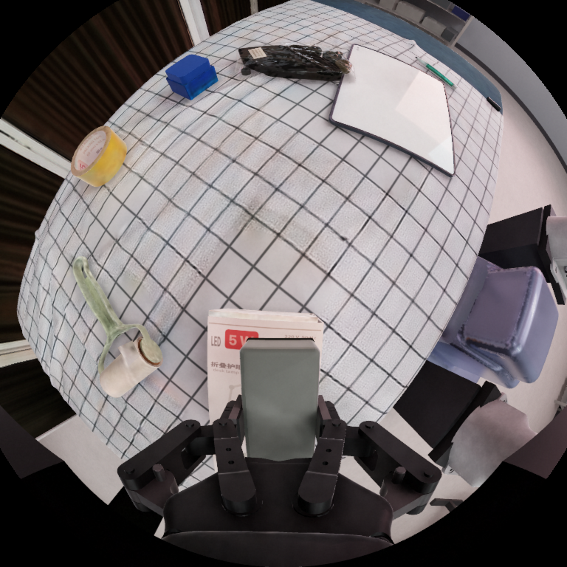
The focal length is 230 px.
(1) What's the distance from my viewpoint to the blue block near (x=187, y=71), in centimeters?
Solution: about 21.6 centimeters
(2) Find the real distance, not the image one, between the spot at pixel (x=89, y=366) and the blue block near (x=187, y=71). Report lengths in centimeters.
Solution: about 49.7 centimeters
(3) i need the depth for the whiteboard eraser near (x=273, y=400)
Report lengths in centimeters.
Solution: about 12.7 centimeters
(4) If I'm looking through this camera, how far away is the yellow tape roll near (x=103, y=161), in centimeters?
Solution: about 22.5 centimeters
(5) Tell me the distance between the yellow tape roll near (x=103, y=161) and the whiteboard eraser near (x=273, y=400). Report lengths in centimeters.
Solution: about 37.6 centimeters
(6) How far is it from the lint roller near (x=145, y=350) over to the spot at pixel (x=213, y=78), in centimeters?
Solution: about 42.9 centimeters
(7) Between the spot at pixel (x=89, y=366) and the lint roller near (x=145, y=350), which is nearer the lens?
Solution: the lint roller near (x=145, y=350)
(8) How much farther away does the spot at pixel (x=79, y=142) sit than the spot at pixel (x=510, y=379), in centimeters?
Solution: about 11.1 centimeters
